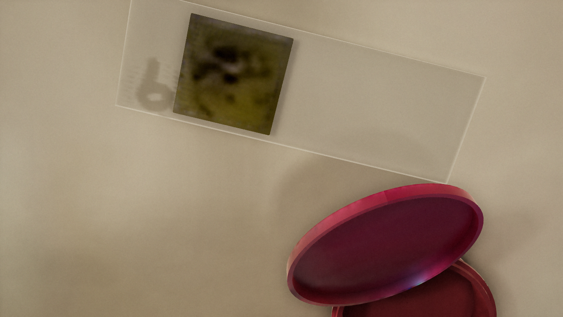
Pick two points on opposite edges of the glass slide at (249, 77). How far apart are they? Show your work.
Real size ~ 7.6 cm
Edges: (123, 47), (467, 129)
Size in pixels = sqrt((467 - 123)**2 + (129 - 47)**2) = 354 px
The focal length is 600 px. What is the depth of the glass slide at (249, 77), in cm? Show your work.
Distance from the camera = focal length * real size / size in pixels = 600 * 7.6 / 354 = 12.9 cm
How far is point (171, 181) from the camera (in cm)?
13.9
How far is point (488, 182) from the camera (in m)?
0.138
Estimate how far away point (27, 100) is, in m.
0.133
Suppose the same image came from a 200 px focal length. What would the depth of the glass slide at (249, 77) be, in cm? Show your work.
Distance from the camera = focal length * real size / size in pixels = 200 * 7.6 / 354 = 4.3 cm
